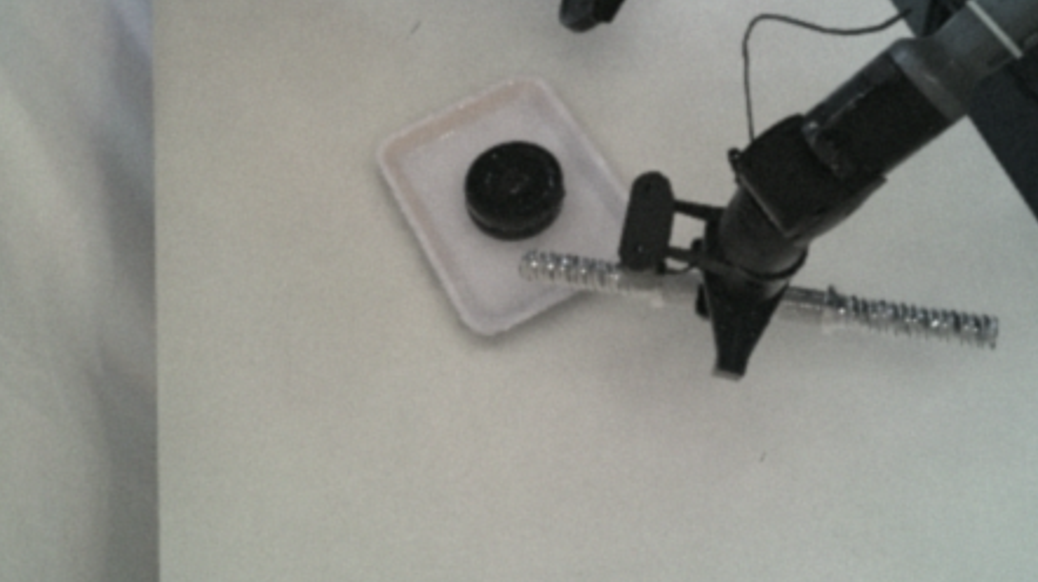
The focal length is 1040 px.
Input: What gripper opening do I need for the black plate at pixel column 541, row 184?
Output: 9.5 cm
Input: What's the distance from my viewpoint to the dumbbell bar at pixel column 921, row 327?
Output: 76.1 cm
